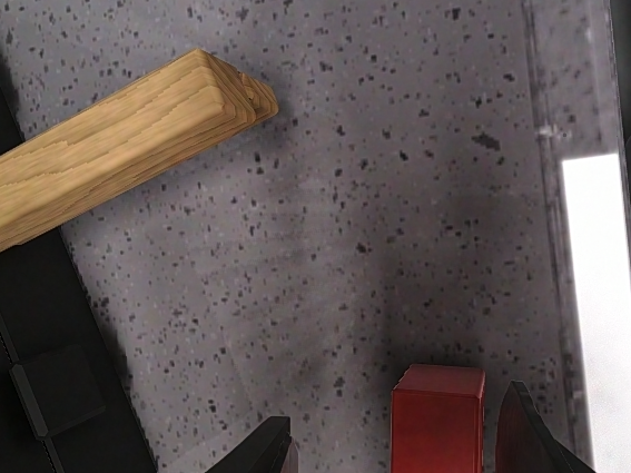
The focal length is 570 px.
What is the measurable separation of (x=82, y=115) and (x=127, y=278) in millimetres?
67

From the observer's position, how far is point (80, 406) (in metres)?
0.156

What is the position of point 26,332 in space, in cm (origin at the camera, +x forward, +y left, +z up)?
(15.9, 7.4, -2.5)

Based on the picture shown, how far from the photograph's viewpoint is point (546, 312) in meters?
0.137

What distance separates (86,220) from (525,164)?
0.130m

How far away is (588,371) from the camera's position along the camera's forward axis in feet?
0.441

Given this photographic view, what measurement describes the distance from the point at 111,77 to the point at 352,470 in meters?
0.133

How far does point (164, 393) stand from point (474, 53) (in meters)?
0.131

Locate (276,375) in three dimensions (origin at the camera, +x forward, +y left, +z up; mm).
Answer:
(164, 10, -40)

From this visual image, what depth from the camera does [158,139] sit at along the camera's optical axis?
119mm

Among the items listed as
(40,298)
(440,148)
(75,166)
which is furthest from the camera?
(40,298)

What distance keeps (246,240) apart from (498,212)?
7.0cm

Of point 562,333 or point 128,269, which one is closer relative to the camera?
point 562,333

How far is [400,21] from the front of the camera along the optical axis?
5.82 inches

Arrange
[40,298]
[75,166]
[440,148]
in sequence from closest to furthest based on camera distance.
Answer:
[75,166]
[440,148]
[40,298]

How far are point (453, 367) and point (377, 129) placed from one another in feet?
0.216

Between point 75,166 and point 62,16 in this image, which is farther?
point 62,16

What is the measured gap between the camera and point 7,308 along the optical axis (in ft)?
0.516

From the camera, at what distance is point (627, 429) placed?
0.432 ft

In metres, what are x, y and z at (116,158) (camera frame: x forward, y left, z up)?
(0.122, 0.039, 0.016)

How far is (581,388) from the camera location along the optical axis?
0.444 ft

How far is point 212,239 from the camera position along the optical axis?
169mm
